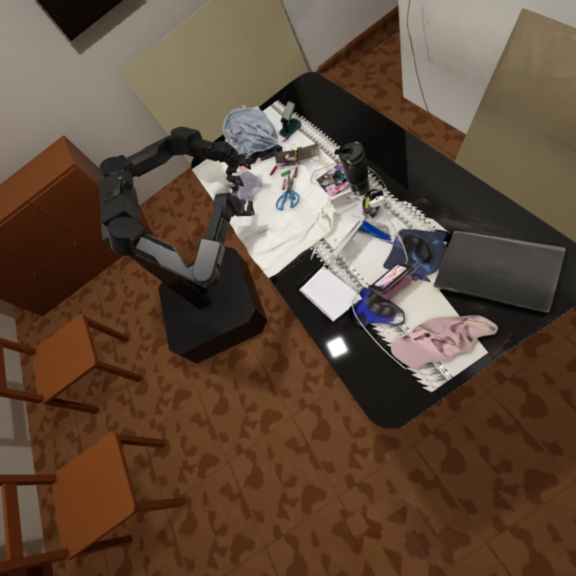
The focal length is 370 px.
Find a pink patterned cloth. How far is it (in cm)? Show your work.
Pixel: (446, 338)
Edges: (397, 359), (485, 318)
Size in the image = sqrt((485 - 397)^2 + (359 - 318)^2) = 97 px
True size: about 31.7 cm
Distance = focal length * true size / size in the image = 370 * 31.7 / 97 = 120.9 cm
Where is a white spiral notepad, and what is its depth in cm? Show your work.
Pixel: (316, 292)
Edges: (317, 307), (341, 280)
Size in the image = sqrt((341 - 317)^2 + (307 - 280)^2) = 36 px
True size: about 14.7 cm
Distance = focal length * true size / size in the image = 370 * 14.7 / 36 = 151.1 cm
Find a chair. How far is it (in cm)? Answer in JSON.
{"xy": [108, 490], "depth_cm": 178.3}
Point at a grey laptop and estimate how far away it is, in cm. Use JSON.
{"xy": [520, 268], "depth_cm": 123.8}
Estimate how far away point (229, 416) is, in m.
2.20
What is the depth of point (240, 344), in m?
2.38
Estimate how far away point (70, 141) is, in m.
2.71
